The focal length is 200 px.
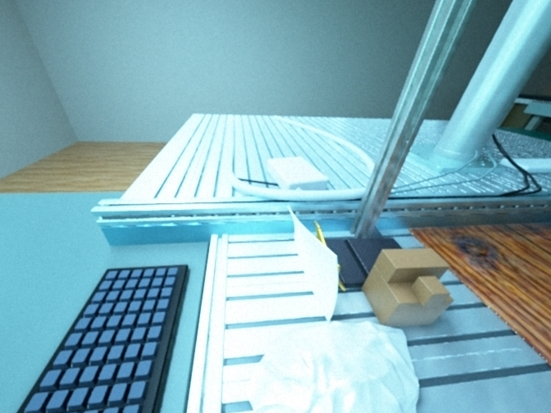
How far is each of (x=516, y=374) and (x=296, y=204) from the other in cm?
35.5

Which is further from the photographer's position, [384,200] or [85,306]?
[384,200]

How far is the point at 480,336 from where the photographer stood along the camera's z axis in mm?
311

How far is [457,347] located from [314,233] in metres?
0.26

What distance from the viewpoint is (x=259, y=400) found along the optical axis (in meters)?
0.21

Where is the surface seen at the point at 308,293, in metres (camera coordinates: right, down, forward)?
(0.050, 0.139, 0.335)

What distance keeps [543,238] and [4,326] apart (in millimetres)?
1001

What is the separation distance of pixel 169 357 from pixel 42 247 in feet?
1.17

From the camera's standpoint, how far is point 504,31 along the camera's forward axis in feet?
1.80

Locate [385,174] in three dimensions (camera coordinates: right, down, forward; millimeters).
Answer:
(182, -55, 359)

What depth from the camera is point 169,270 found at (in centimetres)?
33.1

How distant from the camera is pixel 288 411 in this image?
203 millimetres

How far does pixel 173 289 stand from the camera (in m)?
0.31

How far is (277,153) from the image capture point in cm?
67.2

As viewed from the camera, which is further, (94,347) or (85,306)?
(85,306)

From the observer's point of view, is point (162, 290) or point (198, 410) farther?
point (162, 290)

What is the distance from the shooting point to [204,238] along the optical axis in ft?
1.35

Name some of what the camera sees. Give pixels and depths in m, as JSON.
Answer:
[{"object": "white sheet", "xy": [316, 258], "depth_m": 0.286}, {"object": "notched block", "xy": [402, 274], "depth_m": 0.280}, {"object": "keyboard", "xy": [81, 392], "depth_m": 0.200}]
